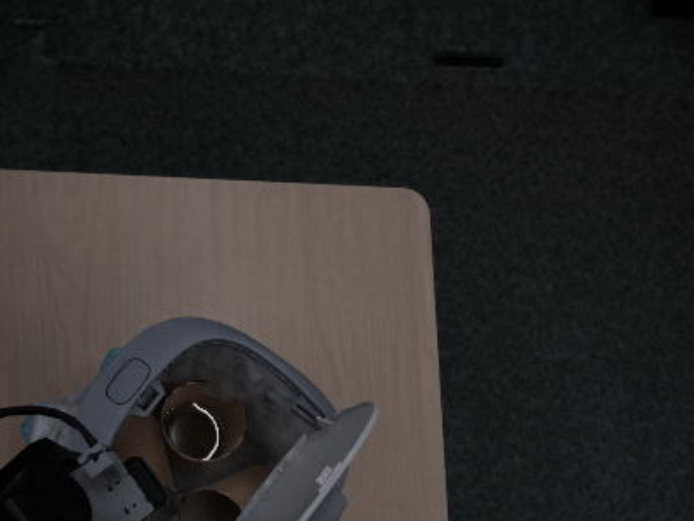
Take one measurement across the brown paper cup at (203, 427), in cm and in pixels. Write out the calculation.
Real size ≈ 7.2 cm
Endpoints: (192, 381), (212, 461)
Size in the image = √((212 - 192)² + (461 - 381)²) = 82 px
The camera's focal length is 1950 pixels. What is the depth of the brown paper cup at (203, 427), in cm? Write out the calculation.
Depth = focal length · real size / size in the image = 1950 · 7.2 / 82 = 171.2 cm
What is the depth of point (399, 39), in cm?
267.1
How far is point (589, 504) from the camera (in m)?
2.59
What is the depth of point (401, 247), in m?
1.90
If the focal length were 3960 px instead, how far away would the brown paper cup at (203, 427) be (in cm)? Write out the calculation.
Depth = focal length · real size / size in the image = 3960 · 7.2 / 82 = 347.7 cm
